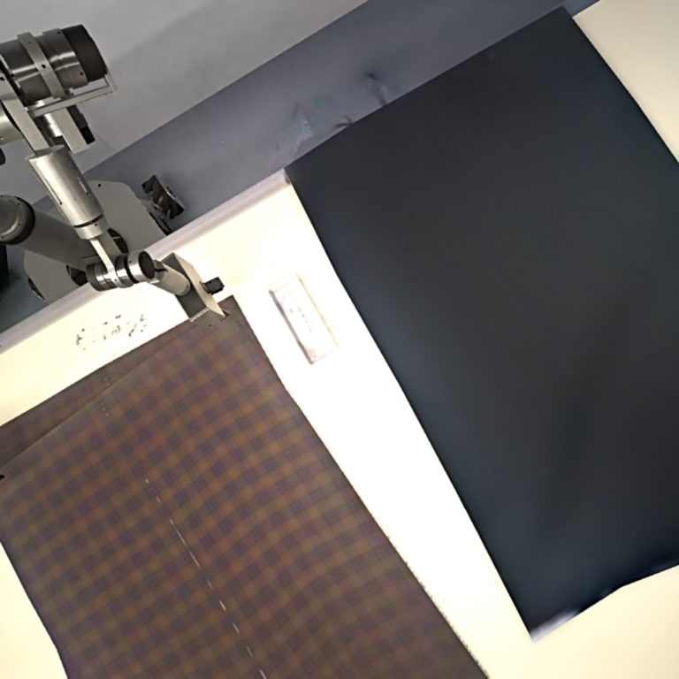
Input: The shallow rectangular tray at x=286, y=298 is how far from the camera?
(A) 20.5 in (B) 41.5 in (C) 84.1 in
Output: (B)
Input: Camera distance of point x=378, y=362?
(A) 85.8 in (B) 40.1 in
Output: (B)
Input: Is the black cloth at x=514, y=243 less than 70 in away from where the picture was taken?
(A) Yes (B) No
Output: (A)
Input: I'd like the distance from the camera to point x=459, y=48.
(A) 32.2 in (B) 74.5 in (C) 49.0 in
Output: (B)
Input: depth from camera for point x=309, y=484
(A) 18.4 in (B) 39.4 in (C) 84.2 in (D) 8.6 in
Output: (B)
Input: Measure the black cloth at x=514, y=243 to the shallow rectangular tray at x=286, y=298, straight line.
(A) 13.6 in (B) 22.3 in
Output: (B)
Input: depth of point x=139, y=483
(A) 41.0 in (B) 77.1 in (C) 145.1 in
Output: (A)
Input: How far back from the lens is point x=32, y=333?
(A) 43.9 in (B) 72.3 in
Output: (A)
